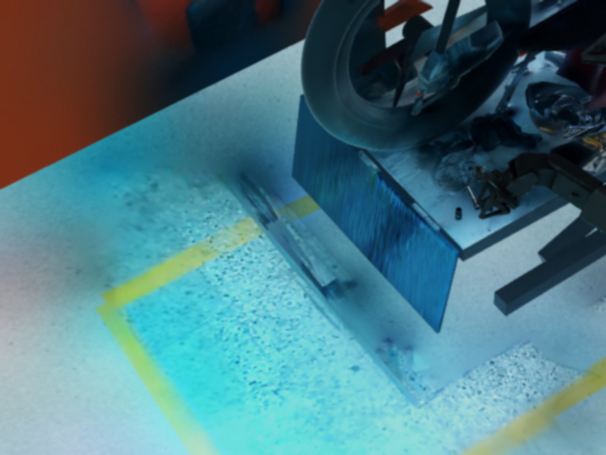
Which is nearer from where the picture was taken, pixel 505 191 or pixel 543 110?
pixel 505 191

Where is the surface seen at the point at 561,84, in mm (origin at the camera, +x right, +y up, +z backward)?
(705, 388, -3551)

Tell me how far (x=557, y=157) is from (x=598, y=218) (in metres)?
0.191

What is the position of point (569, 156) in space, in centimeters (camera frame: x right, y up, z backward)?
(69.0, 18.3, -337.9)

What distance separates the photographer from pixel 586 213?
10.213 ft

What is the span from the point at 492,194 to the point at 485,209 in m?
0.044

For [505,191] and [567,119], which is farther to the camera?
[567,119]

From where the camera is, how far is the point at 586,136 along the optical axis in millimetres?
3417

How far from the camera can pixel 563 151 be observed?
3396 mm

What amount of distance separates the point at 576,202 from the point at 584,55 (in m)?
0.354

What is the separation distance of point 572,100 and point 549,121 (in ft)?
0.407

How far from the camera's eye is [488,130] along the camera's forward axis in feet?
11.527

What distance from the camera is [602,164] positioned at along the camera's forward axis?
11.134 ft

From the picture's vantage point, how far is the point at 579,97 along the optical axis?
11.647 ft

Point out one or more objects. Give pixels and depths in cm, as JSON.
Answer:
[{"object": "dark rag", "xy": [481, 135], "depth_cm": 350.7}]

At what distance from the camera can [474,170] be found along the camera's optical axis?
3.207m

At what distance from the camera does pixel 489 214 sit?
327.9 cm
